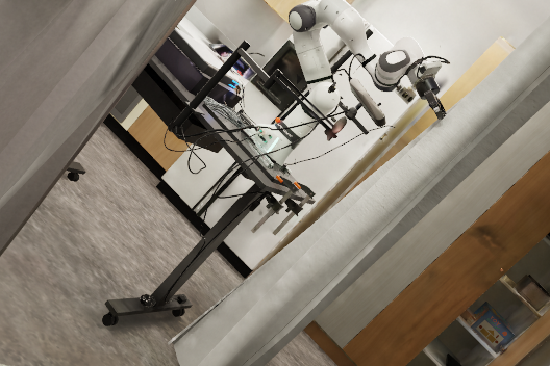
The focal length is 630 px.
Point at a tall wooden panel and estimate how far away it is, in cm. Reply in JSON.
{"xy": [521, 223], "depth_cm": 368.7}
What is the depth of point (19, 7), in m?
0.834
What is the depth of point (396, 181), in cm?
218.5
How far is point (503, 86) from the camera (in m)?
2.092
